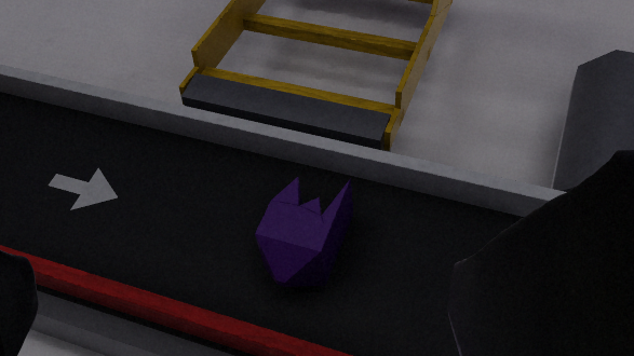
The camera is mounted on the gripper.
What's the spatial distance between the spot at (39, 250) and the spot at (63, 52)? (Unit: m) 0.181 metres
Report the depth value at the spot at (132, 124). (Unit: m) 0.381 metres
The spot at (258, 136) is how far from the camera? (Unit: m) 0.349 metres
From the camera's point of view, which is nearer: the spot at (63, 52) or the spot at (354, 226)? The spot at (354, 226)
What's the length of the vector from the spot at (416, 100) to the spot at (354, 226)? (Unit: m) 0.117 metres
Report the point-to-point distance between the spot at (258, 136) and the spot at (145, 210). (Unit: m) 0.067 metres
What depth would a depth sensor at the camera report for the spot at (39, 250)? (Unit: m) 0.336 metres
camera to the spot at (145, 210) distance pls
(Unit: m) 0.345 metres
